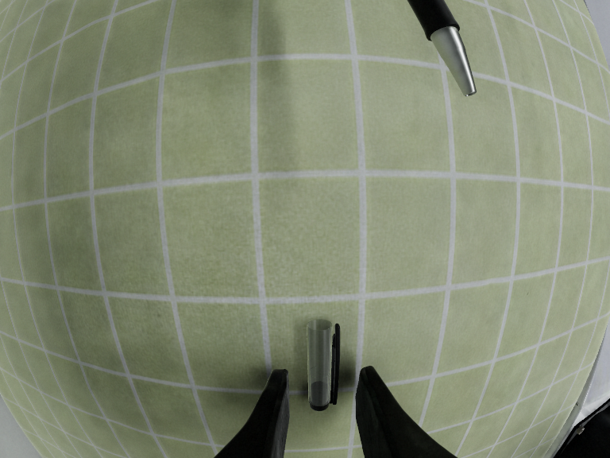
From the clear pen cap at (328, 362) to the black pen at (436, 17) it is 11.4 cm.
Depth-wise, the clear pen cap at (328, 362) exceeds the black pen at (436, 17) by 5.7 cm.
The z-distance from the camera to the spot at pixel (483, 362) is 11.0 cm.
